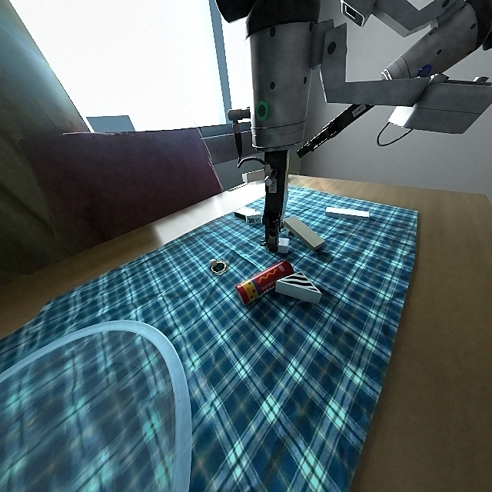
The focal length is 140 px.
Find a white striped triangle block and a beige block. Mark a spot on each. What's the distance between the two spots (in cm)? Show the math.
White striped triangle block: pixel (307, 289), depth ~ 18.3 cm
Beige block: pixel (299, 226), depth ~ 29.7 cm
Gap across the image ~ 10.2 cm
Depth gap = 29.7 - 18.3 = 11.4 cm
Straight-line distance = sqrt(gap across the image**2 + depth gap**2) = sqrt(10.2**2 + 11.4**2) = 15.3 cm
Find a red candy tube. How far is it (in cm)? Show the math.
Pixel: (247, 287)
Edge pixels: (238, 296), (292, 266)
Apparent span = sqrt((292 - 238)**2 + (296 - 266)**2) = 62 px
Actual span ~ 9.0 cm
Distance from the camera = focal length * actual span / apparent span = 140 * 9.0 / 62 = 20.3 cm
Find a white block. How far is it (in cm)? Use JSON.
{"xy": [354, 215], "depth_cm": 33.4}
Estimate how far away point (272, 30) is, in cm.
10.0
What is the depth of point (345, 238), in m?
0.289
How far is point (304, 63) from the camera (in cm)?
11.3
